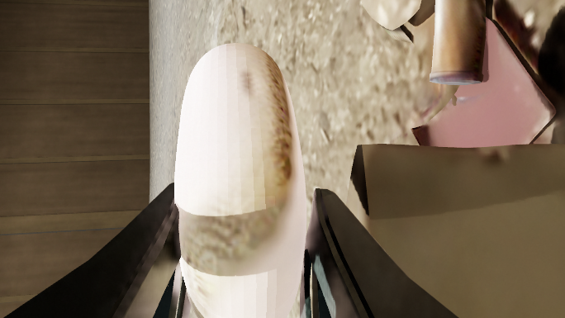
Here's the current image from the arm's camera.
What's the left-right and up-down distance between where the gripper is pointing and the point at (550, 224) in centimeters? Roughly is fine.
10 centimetres to the right, 4 centimetres down
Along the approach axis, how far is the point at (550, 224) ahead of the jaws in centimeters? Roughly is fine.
About 4 centimetres
